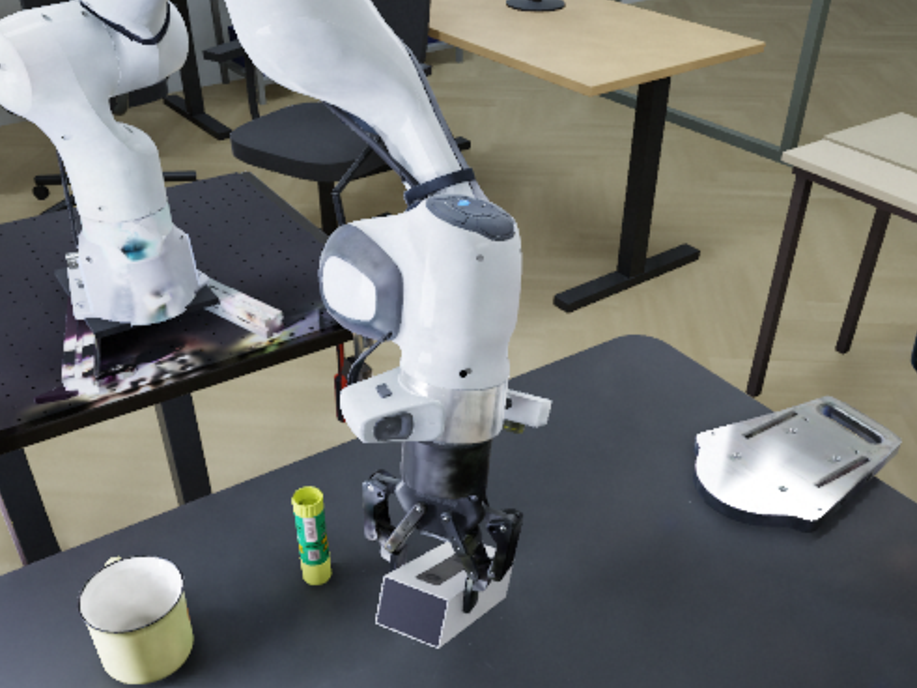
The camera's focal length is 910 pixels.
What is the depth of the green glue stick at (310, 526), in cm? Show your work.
Actual size ≈ 8.5 cm
Edges: (306, 488), (315, 566)
Size in the image = sqrt((315 - 306)^2 + (566 - 488)^2) = 79 px
Depth = focal length * actual size / size in the image = 910 * 8.5 / 79 = 97.9 cm
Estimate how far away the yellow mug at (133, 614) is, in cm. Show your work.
Actual size ≈ 12.1 cm
Edges: (125, 557), (144, 683)
Size in the image = sqrt((144 - 125)^2 + (683 - 557)^2) = 127 px
Depth = focal length * actual size / size in the image = 910 * 12.1 / 127 = 86.7 cm
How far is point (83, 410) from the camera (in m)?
1.13
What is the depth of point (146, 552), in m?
1.01
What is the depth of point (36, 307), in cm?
131.0
